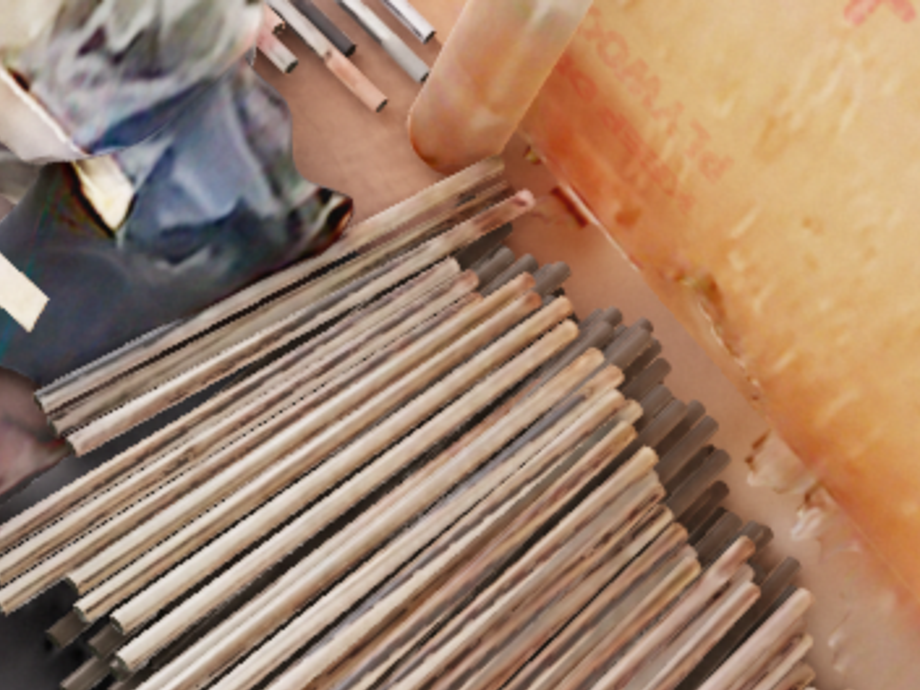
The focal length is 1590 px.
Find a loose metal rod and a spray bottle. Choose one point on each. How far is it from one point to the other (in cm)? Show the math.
Loose metal rod: pixel (314, 45), depth ≈ 106.1 cm
Spray bottle: pixel (482, 92), depth ≈ 98.3 cm
Offset in the image plane ≈ 12.2 cm
Depth offset = 106.1 - 98.3 = 7.8 cm
Total distance = sqrt(offset in the image plane^2 + depth offset^2) = sqrt(12.2^2 + 7.8^2) = 14.5 cm
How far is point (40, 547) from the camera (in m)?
0.844
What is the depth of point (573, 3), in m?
0.917
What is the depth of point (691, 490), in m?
0.965
